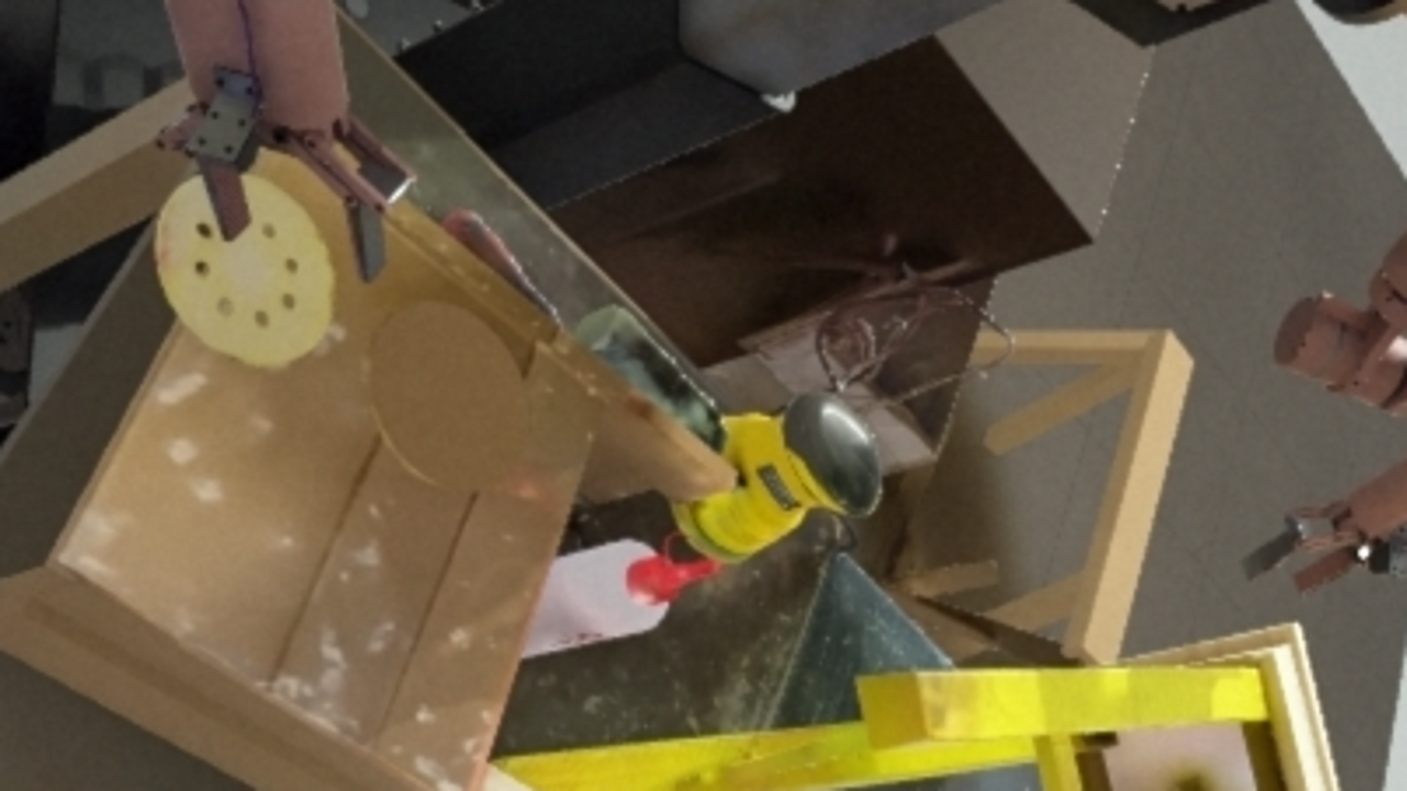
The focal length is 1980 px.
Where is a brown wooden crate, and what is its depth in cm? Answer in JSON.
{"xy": [197, 551], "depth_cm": 111.5}
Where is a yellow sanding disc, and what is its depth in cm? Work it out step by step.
Pixel: (232, 278)
Edge pixels: (171, 196), (318, 342)
Size in pixels = √((318 − 171)² + (342 − 196)²) = 207 px
True size ≈ 11.7 cm
Depth = focal length × true size ÷ size in pixels = 1980 × 11.7 ÷ 207 = 111.9 cm
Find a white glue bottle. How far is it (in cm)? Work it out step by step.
Pixel: (572, 582)
Edge pixels: (578, 553), (597, 640)
Size in pixels = √((597 − 578)² + (640 − 553)²) = 89 px
True size ≈ 5.8 cm
Depth = focal length × true size ÷ size in pixels = 1980 × 5.8 ÷ 89 = 129.0 cm
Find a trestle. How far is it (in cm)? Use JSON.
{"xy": [1139, 481], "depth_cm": 291.8}
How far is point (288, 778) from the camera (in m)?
1.222
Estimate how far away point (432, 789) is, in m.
1.208
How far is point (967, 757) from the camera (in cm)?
172.7
